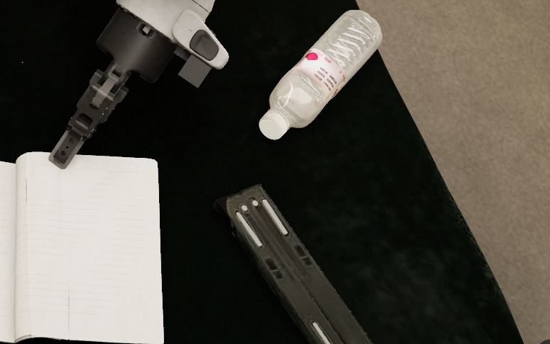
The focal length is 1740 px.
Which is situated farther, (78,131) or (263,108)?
(263,108)

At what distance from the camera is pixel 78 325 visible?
1733mm

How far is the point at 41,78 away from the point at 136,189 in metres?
0.187

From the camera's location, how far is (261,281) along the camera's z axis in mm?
1893

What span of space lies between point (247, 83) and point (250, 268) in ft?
0.834

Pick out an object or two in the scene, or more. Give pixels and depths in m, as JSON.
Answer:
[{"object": "folded white paper", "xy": [68, 238], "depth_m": 1.781}, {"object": "folded laptop stand", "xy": [312, 315], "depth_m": 1.880}, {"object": "clear plastic water bottle", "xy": [346, 46], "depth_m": 2.058}]

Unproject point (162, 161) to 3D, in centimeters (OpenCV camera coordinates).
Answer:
(-12.4, -1.2, 192.5)

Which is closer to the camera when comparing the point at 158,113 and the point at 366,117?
the point at 158,113

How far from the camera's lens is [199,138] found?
196.5cm

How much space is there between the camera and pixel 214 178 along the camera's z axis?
1943 mm

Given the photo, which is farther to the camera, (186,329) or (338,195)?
(338,195)

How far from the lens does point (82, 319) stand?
5.700 feet

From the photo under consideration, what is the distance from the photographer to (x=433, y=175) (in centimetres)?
208.9

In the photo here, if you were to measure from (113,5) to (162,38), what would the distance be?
0.240 m

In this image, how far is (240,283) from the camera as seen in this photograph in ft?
6.165

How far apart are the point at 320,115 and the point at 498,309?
0.308 metres

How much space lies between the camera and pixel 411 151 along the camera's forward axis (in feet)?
6.872

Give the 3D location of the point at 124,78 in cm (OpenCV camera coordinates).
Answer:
(-15.5, -9.6, 179.3)
